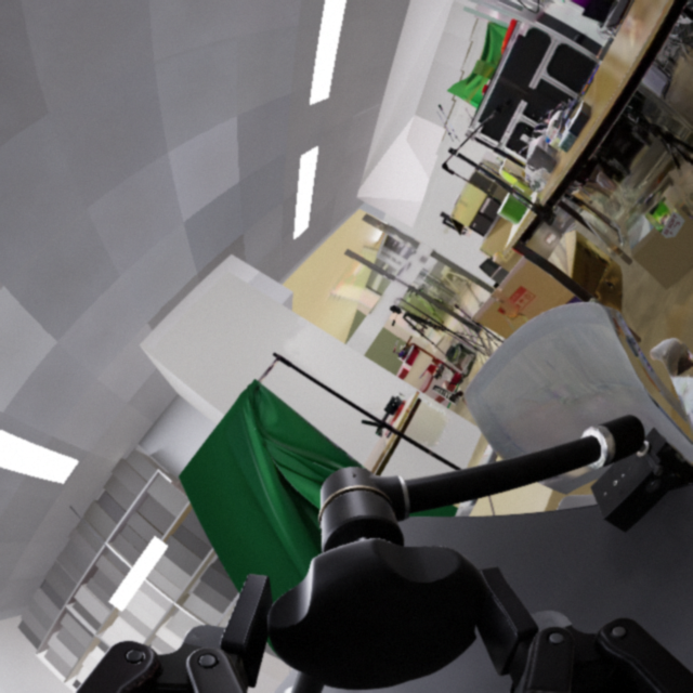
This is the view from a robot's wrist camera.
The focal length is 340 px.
[request] the depth at the knob at (343, 626)? (Unit: centimetres)
[reply] 7.5 cm
[request] Estimate the distance that separates the knob at (343, 626) and the spot at pixel (606, 592). (Unit: centimetres)
[reply] 25.1 cm
[request] Which is farther from the spot the photo was taken from, the spot at pixel (606, 592) or the spot at pixel (257, 585)?
[reply] The spot at pixel (606, 592)
[request] Judging from the image, how far is the spot at pixel (344, 569) from the spot at pixel (632, 487)? (Unit: centimetres)
[reply] 24.7 cm
